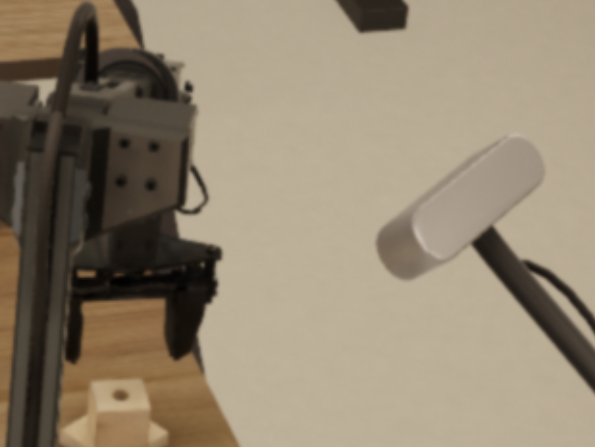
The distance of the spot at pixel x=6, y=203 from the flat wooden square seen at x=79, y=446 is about 0.4 meters.
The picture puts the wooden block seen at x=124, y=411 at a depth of 1.4 meters.
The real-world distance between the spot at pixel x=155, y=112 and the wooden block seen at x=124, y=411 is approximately 0.4 meters.
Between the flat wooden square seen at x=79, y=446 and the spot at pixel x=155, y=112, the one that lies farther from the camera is the flat wooden square seen at x=79, y=446.
